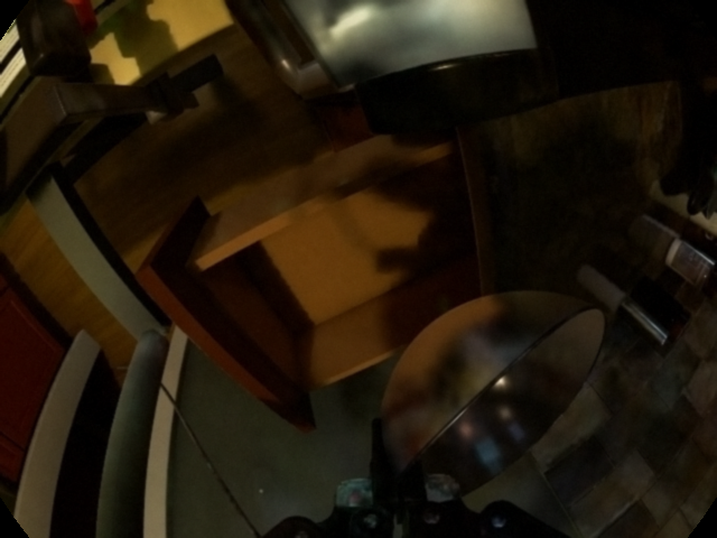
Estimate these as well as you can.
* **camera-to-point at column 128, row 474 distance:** 111 millimetres.
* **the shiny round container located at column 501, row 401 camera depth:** 151 millimetres.
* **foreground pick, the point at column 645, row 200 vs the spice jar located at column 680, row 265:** The point at column 645, row 200.
